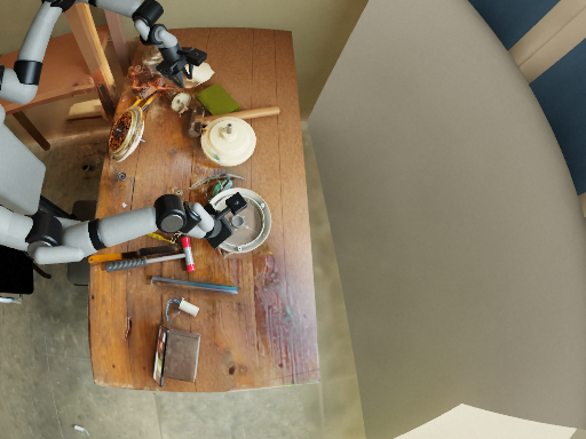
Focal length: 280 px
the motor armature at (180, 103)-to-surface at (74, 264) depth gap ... 29.8 cm
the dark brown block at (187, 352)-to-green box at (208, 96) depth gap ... 29.6 cm
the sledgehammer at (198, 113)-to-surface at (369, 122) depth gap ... 129.4 cm
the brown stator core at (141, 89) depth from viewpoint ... 85.5 cm
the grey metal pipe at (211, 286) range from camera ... 76.8 cm
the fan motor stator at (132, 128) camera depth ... 73.7 cm
